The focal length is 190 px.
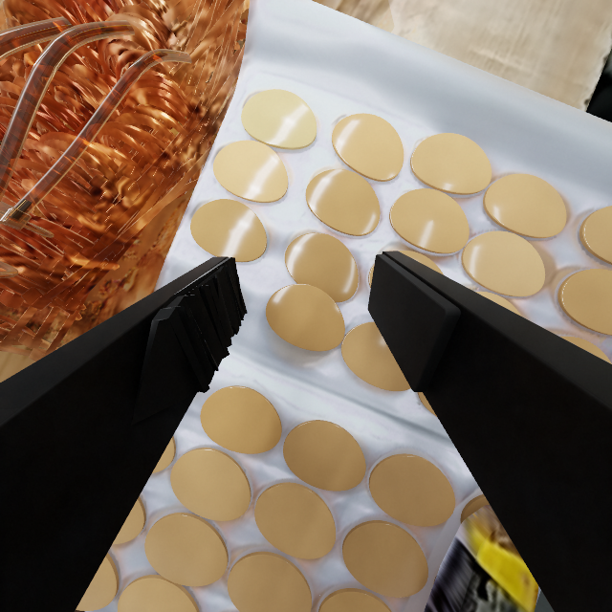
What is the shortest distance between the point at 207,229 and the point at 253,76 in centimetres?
10.7

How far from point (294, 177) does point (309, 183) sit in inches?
0.45

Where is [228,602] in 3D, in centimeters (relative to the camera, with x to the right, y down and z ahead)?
(-4.5, 17.3, 10.9)

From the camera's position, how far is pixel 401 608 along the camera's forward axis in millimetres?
107

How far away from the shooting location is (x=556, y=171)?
0.116m

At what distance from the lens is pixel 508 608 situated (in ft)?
0.292

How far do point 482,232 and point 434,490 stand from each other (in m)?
0.154

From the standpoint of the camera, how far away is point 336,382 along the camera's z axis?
4.53 inches

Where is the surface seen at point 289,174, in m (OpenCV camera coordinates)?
(-0.011, -0.084, 0.119)

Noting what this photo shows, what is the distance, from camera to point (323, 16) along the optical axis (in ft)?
0.351

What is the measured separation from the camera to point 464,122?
0.376 ft

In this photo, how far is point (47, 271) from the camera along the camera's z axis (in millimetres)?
115

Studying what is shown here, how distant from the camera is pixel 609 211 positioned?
11.1 cm

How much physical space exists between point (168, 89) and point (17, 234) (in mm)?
127
